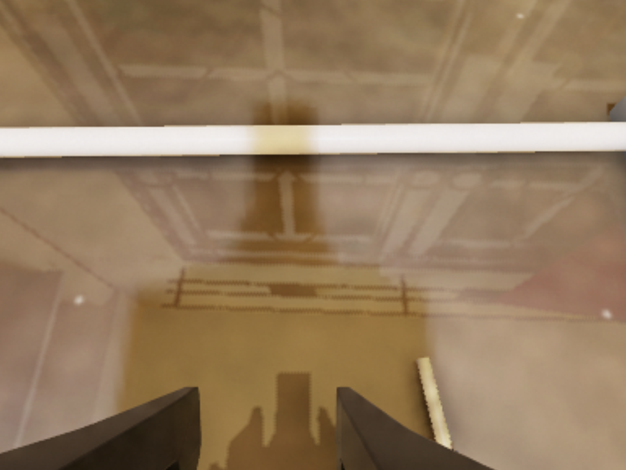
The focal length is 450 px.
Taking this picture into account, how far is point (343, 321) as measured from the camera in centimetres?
16.9

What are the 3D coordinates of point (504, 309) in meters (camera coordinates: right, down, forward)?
(0.071, 0.027, 0.171)

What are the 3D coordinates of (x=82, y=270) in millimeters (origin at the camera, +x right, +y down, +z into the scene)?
(-88, 13, 175)

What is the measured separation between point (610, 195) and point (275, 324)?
0.487 ft

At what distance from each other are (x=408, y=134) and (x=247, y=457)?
0.437 feet

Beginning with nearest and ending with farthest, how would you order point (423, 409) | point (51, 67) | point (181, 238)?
point (423, 409), point (181, 238), point (51, 67)

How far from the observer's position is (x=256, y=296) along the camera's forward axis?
17.2 cm

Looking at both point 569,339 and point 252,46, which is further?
point 252,46

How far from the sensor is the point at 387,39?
22.1 centimetres

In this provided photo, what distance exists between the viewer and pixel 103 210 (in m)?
0.184

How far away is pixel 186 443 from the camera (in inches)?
3.37

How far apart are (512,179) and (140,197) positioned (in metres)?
0.157

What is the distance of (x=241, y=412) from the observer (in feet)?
0.517

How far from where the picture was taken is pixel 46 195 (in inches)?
7.33

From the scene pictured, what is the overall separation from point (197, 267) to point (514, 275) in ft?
0.401

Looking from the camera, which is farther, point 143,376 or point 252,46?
point 252,46

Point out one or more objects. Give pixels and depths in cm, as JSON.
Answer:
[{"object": "white rod", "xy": [565, 134], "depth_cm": 18.7}]

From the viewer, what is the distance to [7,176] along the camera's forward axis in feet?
0.621
